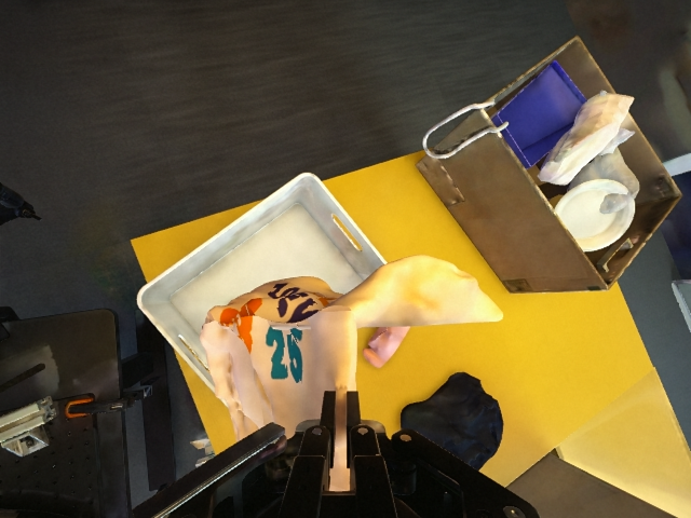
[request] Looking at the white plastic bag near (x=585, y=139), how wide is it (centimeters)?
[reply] 7.7 centimeters.
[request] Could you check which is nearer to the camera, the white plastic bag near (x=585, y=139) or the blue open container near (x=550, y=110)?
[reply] The white plastic bag.
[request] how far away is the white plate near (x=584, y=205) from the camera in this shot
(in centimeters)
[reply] 72.9 centimeters.
